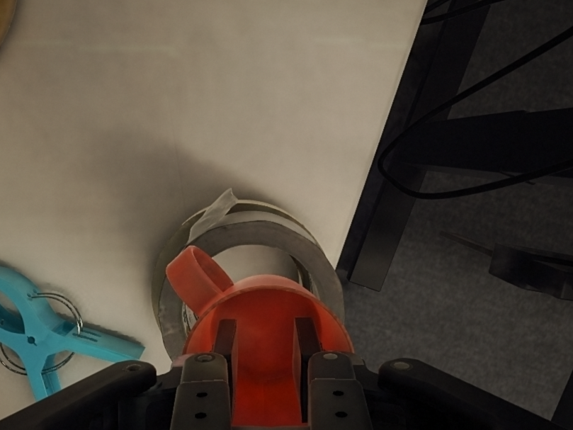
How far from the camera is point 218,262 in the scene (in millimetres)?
345

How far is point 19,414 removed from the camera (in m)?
0.109

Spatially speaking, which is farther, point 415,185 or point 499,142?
point 415,185

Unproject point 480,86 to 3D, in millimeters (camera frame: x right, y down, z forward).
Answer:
(196, -130, 519)

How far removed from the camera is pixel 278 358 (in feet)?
0.687

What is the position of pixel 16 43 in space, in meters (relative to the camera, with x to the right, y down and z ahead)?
(-0.176, -0.112, 0.318)

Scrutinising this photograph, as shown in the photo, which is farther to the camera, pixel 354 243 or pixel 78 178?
pixel 354 243

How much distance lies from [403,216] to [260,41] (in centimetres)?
74.2

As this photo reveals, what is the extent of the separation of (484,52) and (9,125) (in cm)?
100.4

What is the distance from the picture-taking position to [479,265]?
3.717ft

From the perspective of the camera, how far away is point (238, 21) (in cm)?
32.7

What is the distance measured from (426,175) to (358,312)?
33.3 cm

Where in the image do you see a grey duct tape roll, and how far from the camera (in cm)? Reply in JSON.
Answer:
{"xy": [265, 227], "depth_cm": 27.0}

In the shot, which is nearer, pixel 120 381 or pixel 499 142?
pixel 120 381

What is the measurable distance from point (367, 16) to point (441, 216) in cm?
84.0

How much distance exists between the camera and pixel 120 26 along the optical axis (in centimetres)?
32.2

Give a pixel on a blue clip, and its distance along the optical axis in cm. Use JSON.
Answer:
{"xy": [35, 325], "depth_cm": 31.8}

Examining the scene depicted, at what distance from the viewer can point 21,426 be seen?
0.342 ft

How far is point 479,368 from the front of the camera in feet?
3.809
